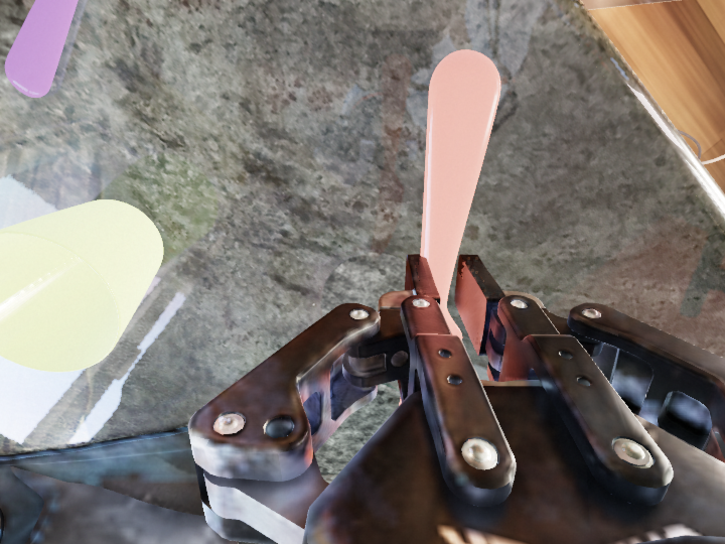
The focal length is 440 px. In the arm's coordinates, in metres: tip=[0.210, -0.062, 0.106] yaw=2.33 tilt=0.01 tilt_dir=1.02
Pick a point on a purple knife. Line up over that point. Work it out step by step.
Purple knife: at (41, 58)
Spot straight below the gripper: (406, 195)
Gap right in the image ≈ -0.196 m
Gap up in the image ≈ 0.074 m
Image right, in the arm's axes = (cos(yaw), sin(yaw)) = (cos(2.33), sin(2.33)) = (-0.688, 0.725)
Image up, in the arm's axes = (-sin(yaw), cos(yaw)) = (-0.725, -0.688)
Move = gap right * image right + gap up * image up = -0.196 * (-0.688, 0.725) + 0.074 * (-0.725, -0.688) = (0.081, -0.193) m
Goal = tip + move = (0.210, -0.062) + (0.081, -0.193) = (0.291, -0.255) m
Length of the move = sqrt(0.081^2 + (-0.193)^2) = 0.209 m
Lined up before the move (within 0.02 m)? 0.209 >= 0.02, so no
